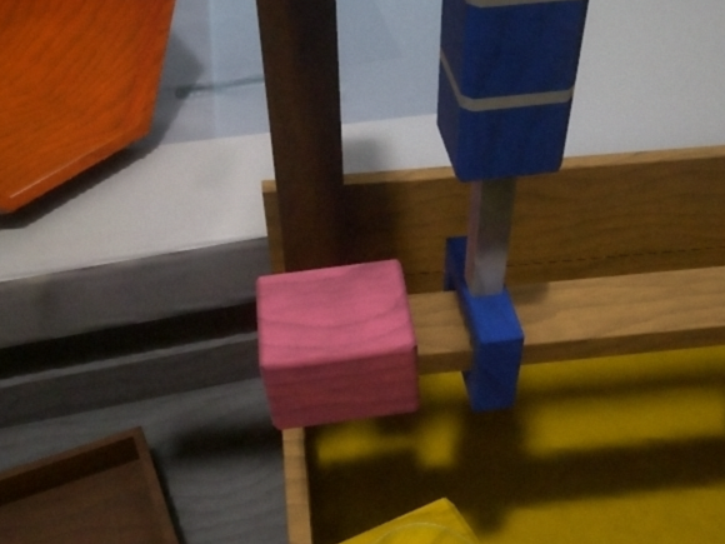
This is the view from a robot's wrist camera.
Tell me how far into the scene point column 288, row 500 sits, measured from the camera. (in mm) 210 mm
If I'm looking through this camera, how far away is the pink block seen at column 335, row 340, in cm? 16.2 cm
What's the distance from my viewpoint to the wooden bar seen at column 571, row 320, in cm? 17.3 cm
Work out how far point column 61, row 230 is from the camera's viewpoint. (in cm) 25.9 cm
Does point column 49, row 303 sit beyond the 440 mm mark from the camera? no
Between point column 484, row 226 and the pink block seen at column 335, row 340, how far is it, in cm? 3.3 cm
